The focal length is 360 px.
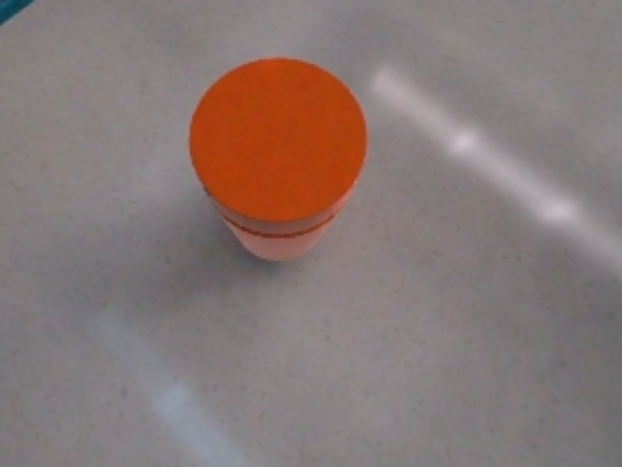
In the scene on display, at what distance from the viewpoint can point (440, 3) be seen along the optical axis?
0.767ft

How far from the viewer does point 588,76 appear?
23.4cm

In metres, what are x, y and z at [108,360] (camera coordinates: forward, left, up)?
(0.184, 0.106, -0.062)

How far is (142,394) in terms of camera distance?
0.602 ft

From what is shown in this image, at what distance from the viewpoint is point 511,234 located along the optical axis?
21.4cm

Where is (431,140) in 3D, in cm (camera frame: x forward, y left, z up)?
(21.8, -6.8, 5.9)

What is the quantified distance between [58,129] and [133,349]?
0.14m

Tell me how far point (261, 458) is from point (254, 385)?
0.100ft

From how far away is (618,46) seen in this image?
23.9cm

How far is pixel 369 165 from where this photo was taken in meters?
0.21

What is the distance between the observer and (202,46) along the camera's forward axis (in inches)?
8.39

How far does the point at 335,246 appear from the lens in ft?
0.67

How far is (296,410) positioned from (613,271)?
0.586ft

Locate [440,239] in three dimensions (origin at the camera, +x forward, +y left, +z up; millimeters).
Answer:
(210, -66, 2)

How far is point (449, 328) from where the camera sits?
0.20 metres
